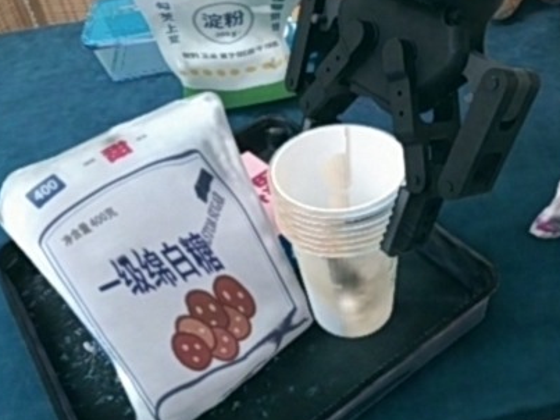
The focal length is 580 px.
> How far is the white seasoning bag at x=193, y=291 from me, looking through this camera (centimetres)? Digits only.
34.3
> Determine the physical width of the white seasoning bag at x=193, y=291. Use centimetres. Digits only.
12.4
